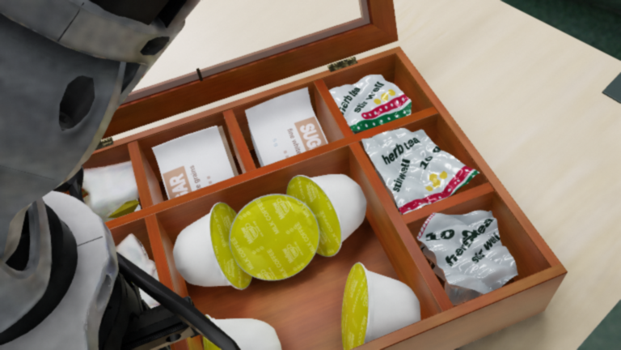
Question: Depth to the white tilted capsule seen at (346, 198), please. (in mm) Answer in a sentence.
Answer: The estimated depth of the white tilted capsule seen at (346, 198) from the camera is 337 mm.

Question: what's the real distance point (489, 237) to the white tilted capsule seen at (346, 198)
(in mm) Answer in a sentence.
Answer: The distance from point (489, 237) to the white tilted capsule seen at (346, 198) is 85 mm.

Question: I'm trying to figure out if point (353, 296) or point (84, 258) is closer to the camera. Which? Answer in a sentence.
Answer: Of point (84, 258) and point (353, 296), the one nearer the lens is point (84, 258).

Question: Report the depth value at point (77, 40). (in mm) Answer in a sentence.
Answer: From where the picture was taken, point (77, 40) is about 99 mm away.

